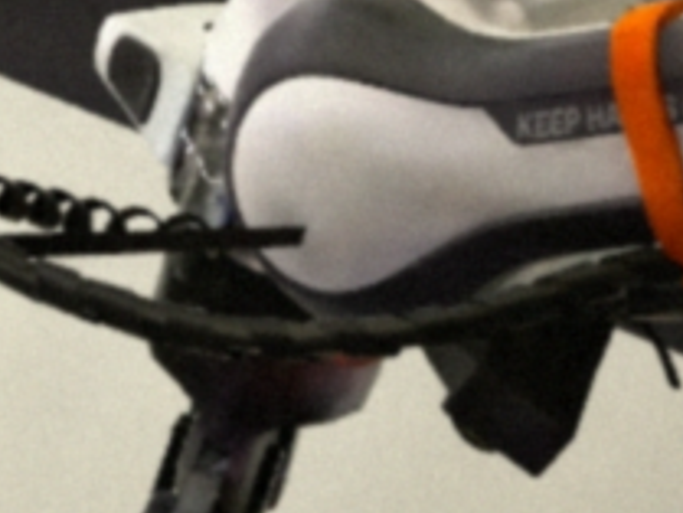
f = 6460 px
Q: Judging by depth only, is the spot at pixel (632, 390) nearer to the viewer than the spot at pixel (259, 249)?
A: No.
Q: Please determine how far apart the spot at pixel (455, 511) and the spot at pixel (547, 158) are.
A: ~0.64 m.
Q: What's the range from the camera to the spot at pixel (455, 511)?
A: ~2.38 m.
